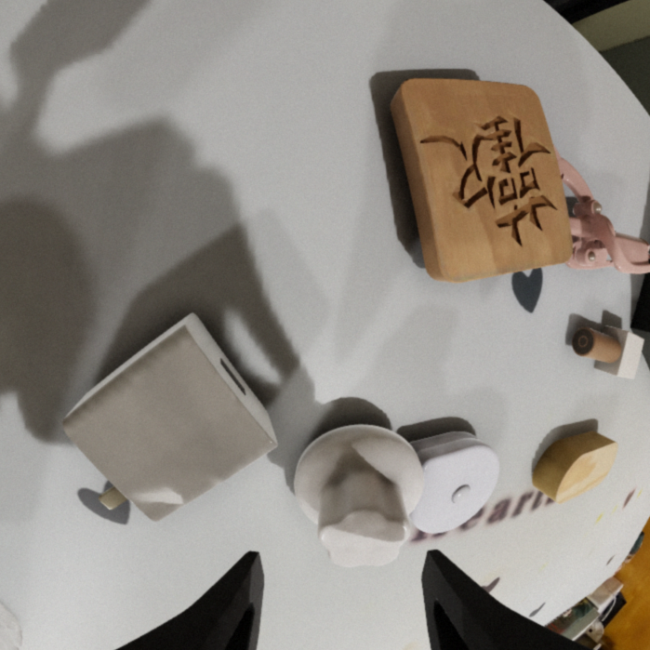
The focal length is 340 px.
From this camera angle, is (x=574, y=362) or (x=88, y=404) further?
(x=574, y=362)

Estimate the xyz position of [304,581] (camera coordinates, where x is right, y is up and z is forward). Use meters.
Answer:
(-0.012, -0.131, 0.140)

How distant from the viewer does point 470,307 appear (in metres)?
0.136

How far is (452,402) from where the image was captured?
0.467 ft

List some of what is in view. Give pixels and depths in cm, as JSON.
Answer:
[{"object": "white block brown cylinder", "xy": [628, 349], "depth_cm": 15.8}, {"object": "white charger plug", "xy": [205, 438], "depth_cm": 8.6}, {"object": "light wooden oval block", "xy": [582, 470], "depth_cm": 16.2}, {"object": "white round-based knob", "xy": [375, 498], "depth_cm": 9.3}, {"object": "brown carved wooden block", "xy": [460, 150], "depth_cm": 10.1}, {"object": "pink clamp", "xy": [589, 256], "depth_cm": 12.7}]

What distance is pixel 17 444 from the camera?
0.091 metres

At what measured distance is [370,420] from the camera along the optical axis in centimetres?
13.2

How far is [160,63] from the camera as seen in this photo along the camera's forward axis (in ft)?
0.277

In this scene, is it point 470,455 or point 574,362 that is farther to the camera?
point 574,362

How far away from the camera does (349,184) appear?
4.41 inches

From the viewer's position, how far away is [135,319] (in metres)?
0.100

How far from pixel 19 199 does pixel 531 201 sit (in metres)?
0.184

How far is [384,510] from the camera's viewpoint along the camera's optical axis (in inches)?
3.54

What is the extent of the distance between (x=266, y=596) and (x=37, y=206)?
199 mm

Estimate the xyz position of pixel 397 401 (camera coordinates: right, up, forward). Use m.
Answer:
(0.029, -0.031, 0.133)

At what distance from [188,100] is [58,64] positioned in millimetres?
59

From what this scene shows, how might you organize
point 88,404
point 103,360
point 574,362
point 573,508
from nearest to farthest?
1. point 88,404
2. point 103,360
3. point 574,362
4. point 573,508

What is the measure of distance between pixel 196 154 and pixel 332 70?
0.059 m
